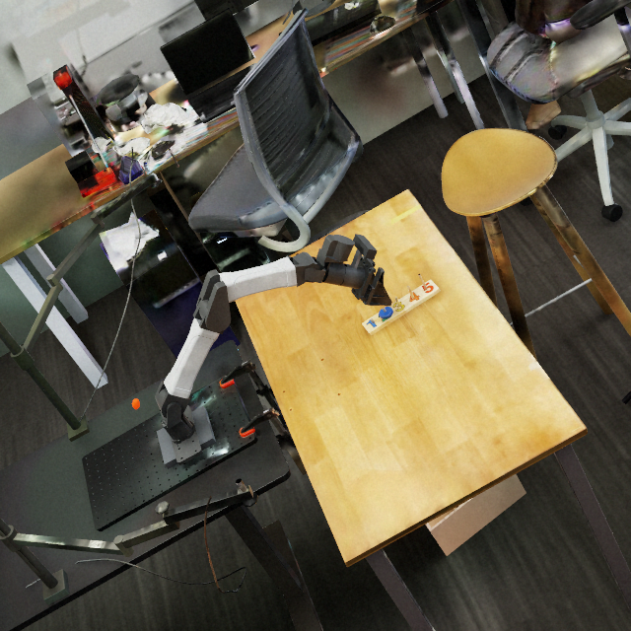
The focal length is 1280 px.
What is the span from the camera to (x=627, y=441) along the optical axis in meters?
3.730

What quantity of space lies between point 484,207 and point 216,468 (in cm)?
99.4

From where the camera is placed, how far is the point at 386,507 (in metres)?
2.841

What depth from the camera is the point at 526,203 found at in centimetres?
475.5

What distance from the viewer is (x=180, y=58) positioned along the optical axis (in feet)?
16.054

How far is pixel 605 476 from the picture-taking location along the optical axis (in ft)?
12.034

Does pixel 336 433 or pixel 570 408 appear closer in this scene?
pixel 570 408

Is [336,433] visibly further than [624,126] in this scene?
No

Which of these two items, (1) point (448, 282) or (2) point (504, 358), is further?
(1) point (448, 282)

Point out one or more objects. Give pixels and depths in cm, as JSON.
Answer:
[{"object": "chair", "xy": [604, 45], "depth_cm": 422.2}, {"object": "wooden stool", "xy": [468, 188], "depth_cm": 355.0}, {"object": "wooden peg stand", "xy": [418, 299], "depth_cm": 331.5}]

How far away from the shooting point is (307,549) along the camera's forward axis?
13.012 feet

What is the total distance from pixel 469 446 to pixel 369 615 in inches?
39.38

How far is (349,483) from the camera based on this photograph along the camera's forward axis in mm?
2947

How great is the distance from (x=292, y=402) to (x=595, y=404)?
43.78 inches

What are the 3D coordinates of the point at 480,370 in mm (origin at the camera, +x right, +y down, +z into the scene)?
(391, 129, 3035)

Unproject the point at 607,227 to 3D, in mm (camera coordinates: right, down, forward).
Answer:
(1020, -308, 4475)

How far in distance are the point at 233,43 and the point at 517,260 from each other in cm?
137.4

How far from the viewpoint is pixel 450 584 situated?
362.7 centimetres
